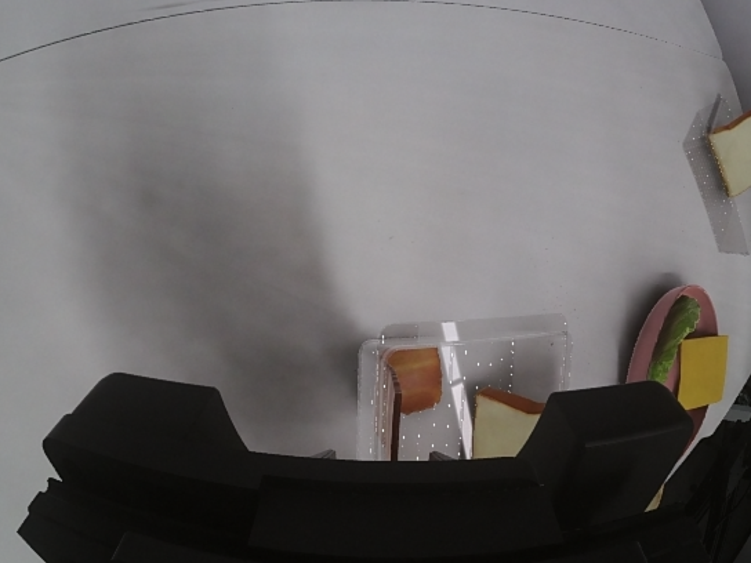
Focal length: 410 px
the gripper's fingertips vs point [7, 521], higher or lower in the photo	Higher
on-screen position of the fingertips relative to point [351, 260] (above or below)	Below
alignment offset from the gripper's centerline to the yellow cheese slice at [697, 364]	Right by 37.6cm, down by 13.4cm
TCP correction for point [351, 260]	Left by 2.0cm, up by 3.8cm
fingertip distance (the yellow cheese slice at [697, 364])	44.6cm
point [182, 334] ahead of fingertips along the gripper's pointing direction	6.2cm
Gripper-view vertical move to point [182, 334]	Up
